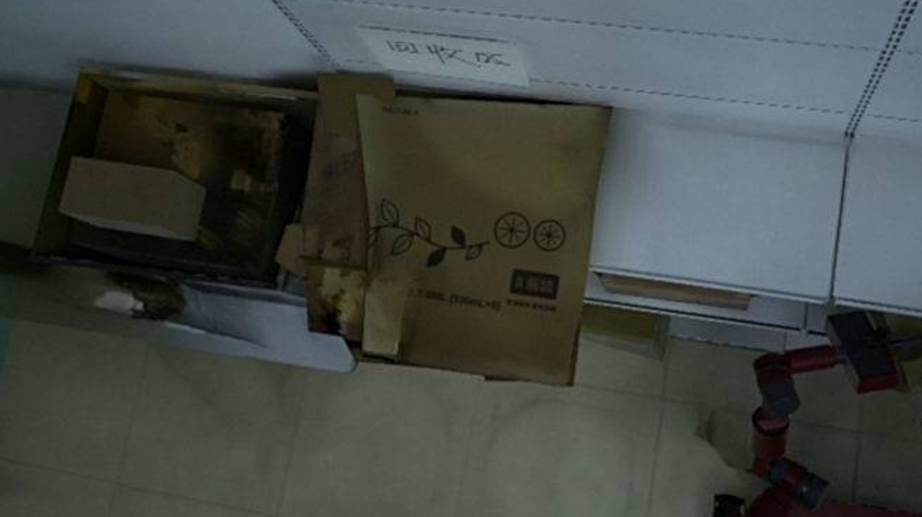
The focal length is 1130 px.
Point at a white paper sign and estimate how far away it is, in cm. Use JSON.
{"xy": [435, 52], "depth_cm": 185.2}
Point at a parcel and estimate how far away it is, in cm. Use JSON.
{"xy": [147, 202], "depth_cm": 217.6}
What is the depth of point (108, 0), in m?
2.05
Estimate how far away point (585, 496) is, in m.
3.00
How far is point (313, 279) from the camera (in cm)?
200.1
